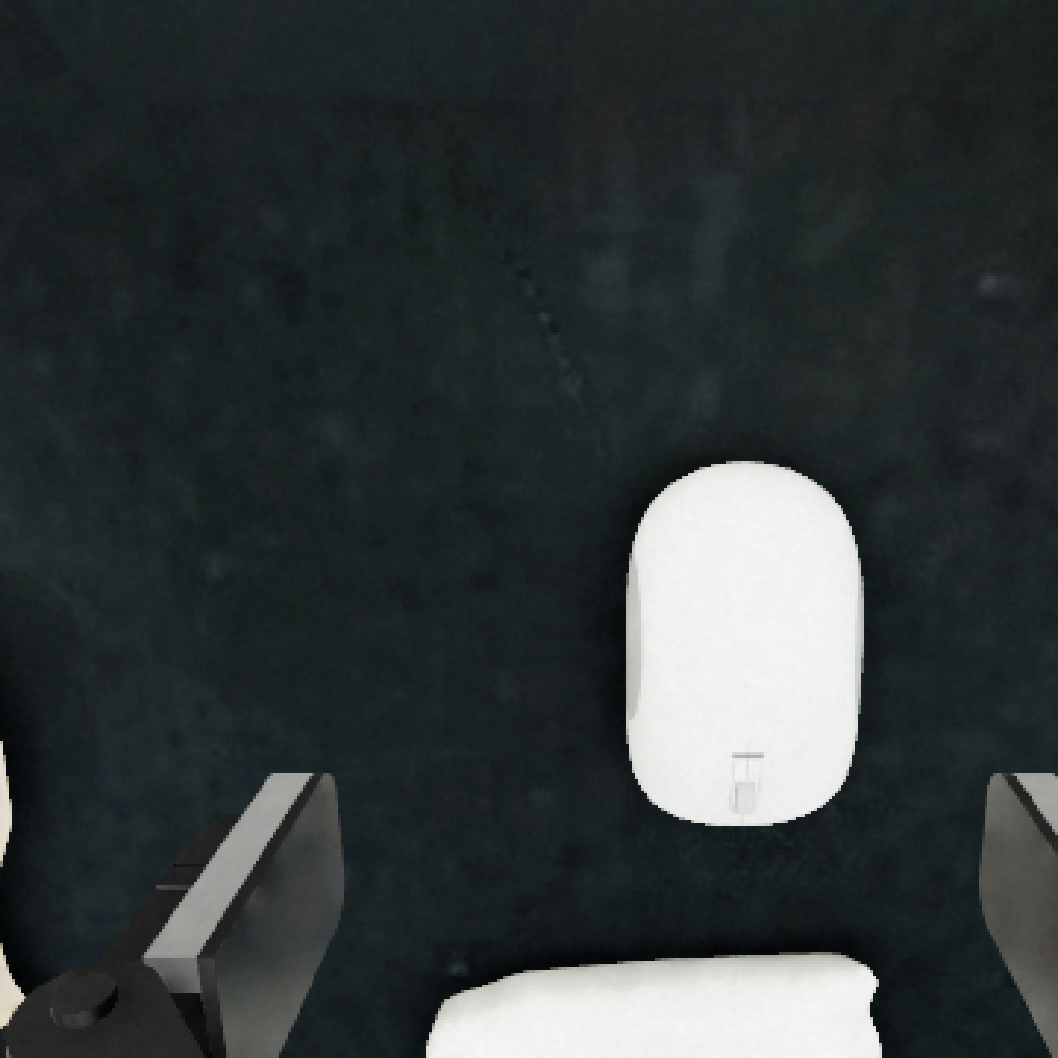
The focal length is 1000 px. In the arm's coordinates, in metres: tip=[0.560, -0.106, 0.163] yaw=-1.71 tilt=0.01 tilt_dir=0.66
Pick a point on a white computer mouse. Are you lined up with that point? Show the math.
White computer mouse: pixel (739, 618)
Going straight down, the gripper lands at: (657, 572)
Error right in the picture ≈ 0.019 m
Error up in the picture ≈ -0.008 m
Picture right, in the arm's axes = (cos(yaw), sin(yaw)) = (cos(-1.71), sin(-1.71)) = (-0.139, -0.990)
Picture up, in the arm's axes = (-sin(yaw), cos(yaw)) = (0.990, -0.139)
Move = error right · picture right + error up · picture up = 0.019 · (-0.139, -0.990) + (-0.008) · (0.990, -0.139) = (-0.011, -0.018) m
New position = tip + move = (0.560, -0.106) + (-0.011, -0.018) = (0.549, -0.124) m
Length of the move = √((-0.011)² + (-0.018)²) = 0.021 m
Lined up (within 0.02 m)? 0.021 ≥ 0.02, so no
